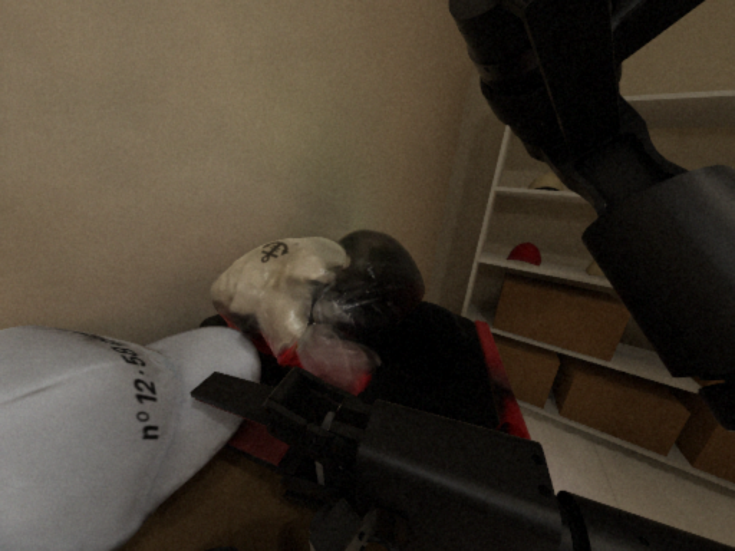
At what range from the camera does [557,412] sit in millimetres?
1324

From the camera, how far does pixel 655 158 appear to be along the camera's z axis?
0.509 feet

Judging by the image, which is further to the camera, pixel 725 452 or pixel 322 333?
pixel 725 452

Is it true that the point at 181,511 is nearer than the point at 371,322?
Yes

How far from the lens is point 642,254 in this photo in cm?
13.9

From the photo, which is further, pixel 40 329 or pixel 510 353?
pixel 510 353

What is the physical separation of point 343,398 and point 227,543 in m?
0.136

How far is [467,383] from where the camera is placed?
374mm

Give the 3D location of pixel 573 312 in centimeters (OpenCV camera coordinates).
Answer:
(97.2, 17.3, 119.6)

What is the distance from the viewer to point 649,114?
1.057 metres

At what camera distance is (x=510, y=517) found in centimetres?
11.2

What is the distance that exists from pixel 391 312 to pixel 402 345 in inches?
2.24

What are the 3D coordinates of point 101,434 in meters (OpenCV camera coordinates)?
(-0.156, 0.093, 0.148)

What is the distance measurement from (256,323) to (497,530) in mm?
238

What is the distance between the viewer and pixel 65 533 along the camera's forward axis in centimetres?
12.3

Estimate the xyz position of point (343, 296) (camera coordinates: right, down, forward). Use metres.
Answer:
(-0.027, 0.024, 0.288)

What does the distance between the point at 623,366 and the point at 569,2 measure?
1.578m

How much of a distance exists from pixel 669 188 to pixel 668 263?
40 mm

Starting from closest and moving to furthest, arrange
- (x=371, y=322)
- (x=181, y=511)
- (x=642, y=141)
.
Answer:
1. (x=642, y=141)
2. (x=181, y=511)
3. (x=371, y=322)

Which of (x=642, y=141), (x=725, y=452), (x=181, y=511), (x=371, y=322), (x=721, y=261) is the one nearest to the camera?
(x=721, y=261)

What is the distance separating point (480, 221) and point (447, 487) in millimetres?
1705

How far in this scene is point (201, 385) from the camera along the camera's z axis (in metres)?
0.196

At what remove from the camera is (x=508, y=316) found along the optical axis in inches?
52.39
